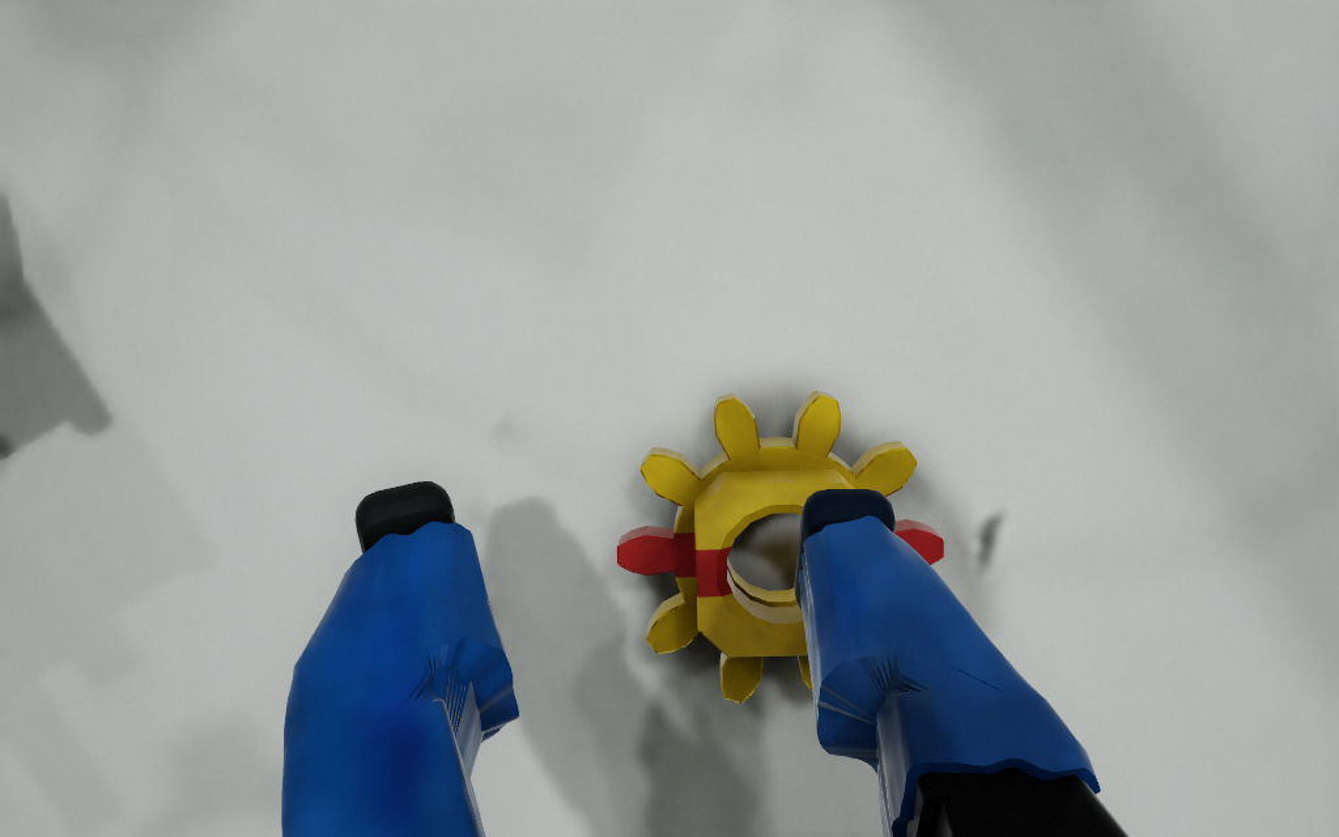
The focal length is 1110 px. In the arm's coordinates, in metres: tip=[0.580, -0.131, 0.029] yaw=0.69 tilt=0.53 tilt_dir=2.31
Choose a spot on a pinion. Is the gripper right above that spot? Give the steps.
Pinion: pixel (700, 547)
Spot straight below the gripper: (690, 488)
Error right in the image ≈ 0.001 m
Error up in the image ≈ -0.006 m
Image right, in the arm's axes = (cos(yaw), sin(yaw)) = (cos(0.69), sin(0.69)) = (0.771, 0.637)
Image up, in the arm's axes = (-sin(yaw), cos(yaw)) = (-0.637, 0.771)
Move = error right · image right + error up · image up = 0.001 · (0.771, 0.637) + (-0.006) · (-0.637, 0.771) = (0.005, -0.004) m
New position = tip + move = (0.580, -0.131) + (0.005, -0.004) = (0.585, -0.135) m
Distance to move = √(0.005² + (-0.004)²) = 0.006 m
Lined up (within 0.02 m)? 0.006 < 0.02, so yes
